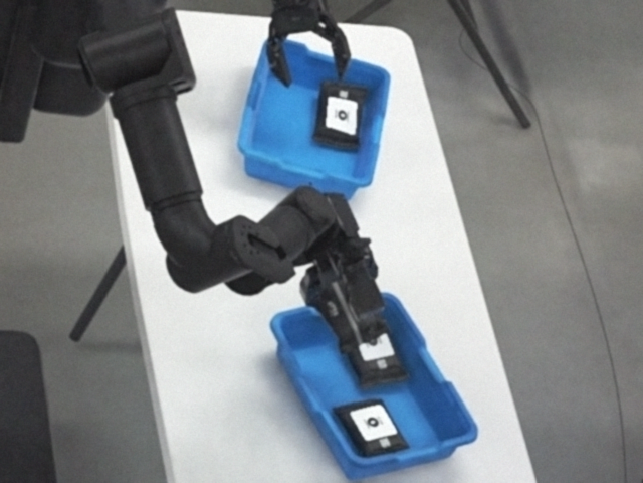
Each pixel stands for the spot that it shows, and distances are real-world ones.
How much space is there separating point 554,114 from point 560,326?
0.684m

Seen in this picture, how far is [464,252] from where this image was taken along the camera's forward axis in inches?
170.32

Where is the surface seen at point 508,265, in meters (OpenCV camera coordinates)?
(0.408, 0.051, 5.464)

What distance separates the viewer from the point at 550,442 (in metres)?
5.128

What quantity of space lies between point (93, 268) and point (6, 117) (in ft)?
4.845

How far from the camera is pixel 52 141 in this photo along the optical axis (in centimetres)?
537.8

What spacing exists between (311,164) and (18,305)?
3.002ft

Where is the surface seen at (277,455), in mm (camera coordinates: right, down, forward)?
(-68, 332, 3904)

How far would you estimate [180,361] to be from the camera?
398.8 cm

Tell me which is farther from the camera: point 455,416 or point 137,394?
point 137,394

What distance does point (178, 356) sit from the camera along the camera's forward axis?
3994 mm

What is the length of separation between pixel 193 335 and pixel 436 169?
0.650m

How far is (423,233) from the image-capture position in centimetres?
433.2

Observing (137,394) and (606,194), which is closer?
(137,394)

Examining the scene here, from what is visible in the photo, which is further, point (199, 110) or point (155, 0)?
point (199, 110)

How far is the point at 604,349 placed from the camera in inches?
210.84

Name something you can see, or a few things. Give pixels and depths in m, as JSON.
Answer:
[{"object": "black package", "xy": [347, 125], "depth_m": 4.423}]

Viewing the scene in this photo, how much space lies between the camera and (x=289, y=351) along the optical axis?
3.952 m
